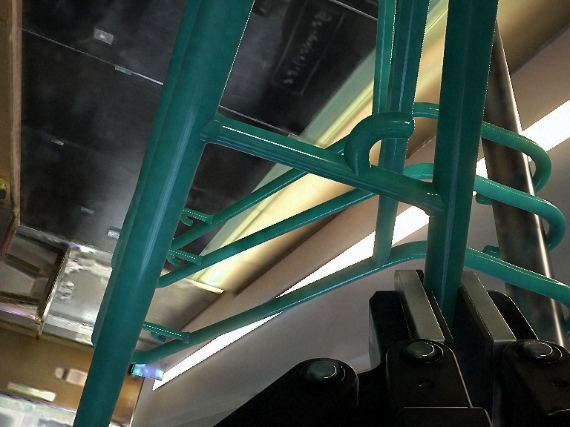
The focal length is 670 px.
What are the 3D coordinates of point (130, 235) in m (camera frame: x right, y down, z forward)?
(-0.033, 0.005, 0.142)

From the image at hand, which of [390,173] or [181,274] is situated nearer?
[390,173]

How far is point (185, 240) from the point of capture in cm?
51.7

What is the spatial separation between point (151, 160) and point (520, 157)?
0.778ft

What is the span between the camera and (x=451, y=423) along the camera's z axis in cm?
9.2

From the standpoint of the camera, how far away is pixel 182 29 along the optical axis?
0.21 meters

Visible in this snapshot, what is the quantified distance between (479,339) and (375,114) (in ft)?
0.16

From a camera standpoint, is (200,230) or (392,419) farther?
(200,230)

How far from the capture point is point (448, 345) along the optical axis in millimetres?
129

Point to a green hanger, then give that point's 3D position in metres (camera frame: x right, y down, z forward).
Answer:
(223, 30), at (-0.011, -0.032, 0.116)

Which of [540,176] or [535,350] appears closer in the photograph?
[535,350]

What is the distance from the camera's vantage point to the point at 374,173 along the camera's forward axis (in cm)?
13.4

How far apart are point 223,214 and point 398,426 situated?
0.39 m

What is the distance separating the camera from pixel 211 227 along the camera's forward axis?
496 millimetres

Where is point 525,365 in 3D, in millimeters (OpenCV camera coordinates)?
(41, 26, 115)

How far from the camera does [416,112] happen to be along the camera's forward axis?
37.4 centimetres

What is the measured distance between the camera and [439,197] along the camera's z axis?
0.446ft

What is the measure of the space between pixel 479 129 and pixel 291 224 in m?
0.28
